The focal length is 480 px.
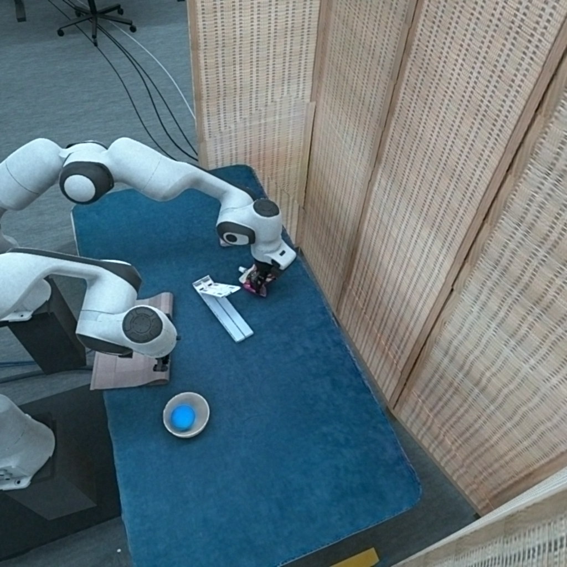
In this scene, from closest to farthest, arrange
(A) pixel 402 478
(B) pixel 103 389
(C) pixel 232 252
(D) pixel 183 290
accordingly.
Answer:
(A) pixel 402 478 → (B) pixel 103 389 → (D) pixel 183 290 → (C) pixel 232 252

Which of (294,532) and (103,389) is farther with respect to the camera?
(103,389)

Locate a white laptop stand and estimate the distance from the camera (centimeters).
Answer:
(220, 291), 139.1 centimeters

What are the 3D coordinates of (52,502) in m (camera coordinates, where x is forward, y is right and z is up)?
(1.332, -0.644, -0.611)

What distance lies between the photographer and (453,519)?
5.867ft

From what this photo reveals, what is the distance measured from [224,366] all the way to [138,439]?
29.9cm

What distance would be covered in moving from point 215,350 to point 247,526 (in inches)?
19.00

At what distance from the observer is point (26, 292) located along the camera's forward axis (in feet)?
2.572

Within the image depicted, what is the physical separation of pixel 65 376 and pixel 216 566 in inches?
52.51

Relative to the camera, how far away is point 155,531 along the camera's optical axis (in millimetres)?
1107

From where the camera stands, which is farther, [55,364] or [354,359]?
[55,364]

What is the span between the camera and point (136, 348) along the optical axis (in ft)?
2.959

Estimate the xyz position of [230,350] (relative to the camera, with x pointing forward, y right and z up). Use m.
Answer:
(1.407, -0.156, -0.197)

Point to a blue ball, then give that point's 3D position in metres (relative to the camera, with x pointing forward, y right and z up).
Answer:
(187,415), at (1.218, -0.245, -0.337)

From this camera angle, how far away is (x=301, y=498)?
1.160 m

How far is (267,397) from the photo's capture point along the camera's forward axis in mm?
1318

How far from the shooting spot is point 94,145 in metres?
1.195

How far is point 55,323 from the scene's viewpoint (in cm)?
151.8

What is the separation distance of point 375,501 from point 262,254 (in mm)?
698
